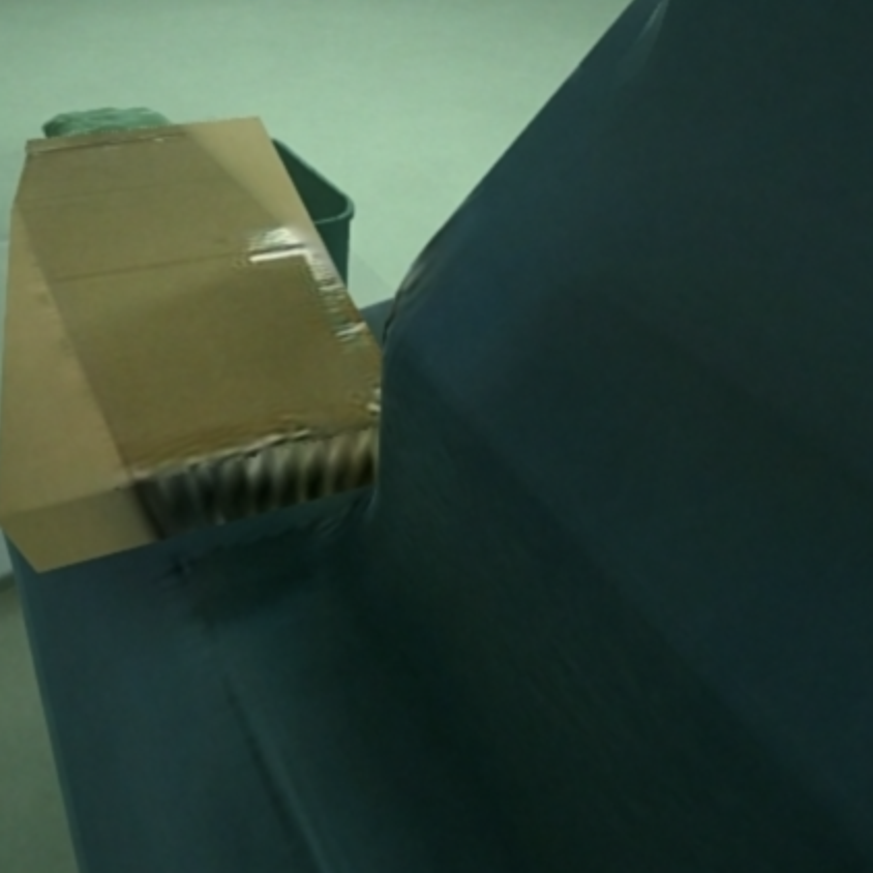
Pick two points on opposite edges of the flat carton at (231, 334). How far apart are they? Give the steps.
True size ≈ 19.0 cm
Endpoints: (2, 359), (363, 321)
Apparent size = √((363 − 2)² + (359 − 321)²) = 363 px
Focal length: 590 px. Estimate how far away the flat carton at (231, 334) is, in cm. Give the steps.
Depth = focal length × true size / apparent size = 590 × 19.0 / 363 = 30.9 cm
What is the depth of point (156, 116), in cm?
86.7
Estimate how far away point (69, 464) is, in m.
0.260
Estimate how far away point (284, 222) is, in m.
0.412
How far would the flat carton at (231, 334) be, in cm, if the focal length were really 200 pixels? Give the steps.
Depth = focal length × true size / apparent size = 200 × 19.0 / 363 = 10.5 cm
